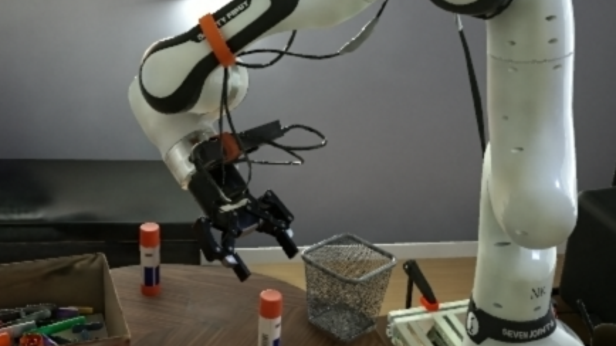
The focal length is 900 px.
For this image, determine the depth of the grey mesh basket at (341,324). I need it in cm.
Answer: 117 cm
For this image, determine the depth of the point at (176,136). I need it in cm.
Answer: 128 cm
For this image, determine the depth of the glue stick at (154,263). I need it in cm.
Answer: 124 cm
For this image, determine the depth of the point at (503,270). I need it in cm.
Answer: 128 cm
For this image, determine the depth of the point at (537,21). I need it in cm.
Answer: 112 cm
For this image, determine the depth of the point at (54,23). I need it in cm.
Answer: 294 cm
